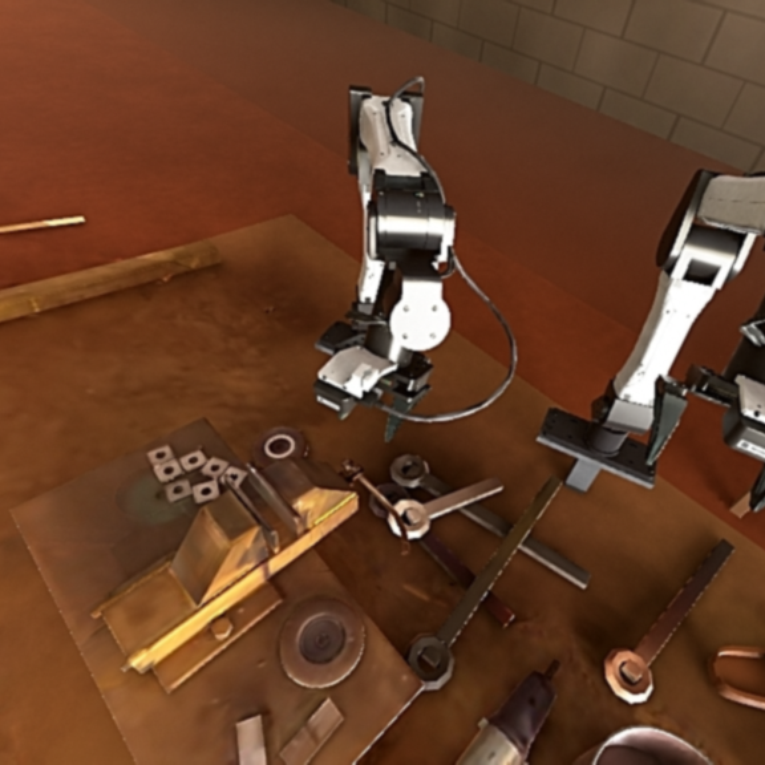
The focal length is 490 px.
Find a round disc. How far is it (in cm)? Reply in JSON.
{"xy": [310, 655], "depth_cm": 58.5}
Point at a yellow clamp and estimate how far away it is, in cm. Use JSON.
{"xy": [156, 618], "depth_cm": 54.9}
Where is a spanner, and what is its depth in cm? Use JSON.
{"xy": [444, 636], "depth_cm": 70.5}
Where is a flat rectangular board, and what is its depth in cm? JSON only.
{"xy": [69, 521], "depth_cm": 65.5}
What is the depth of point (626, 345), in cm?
129.9
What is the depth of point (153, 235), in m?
1.33
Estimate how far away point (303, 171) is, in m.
1.72
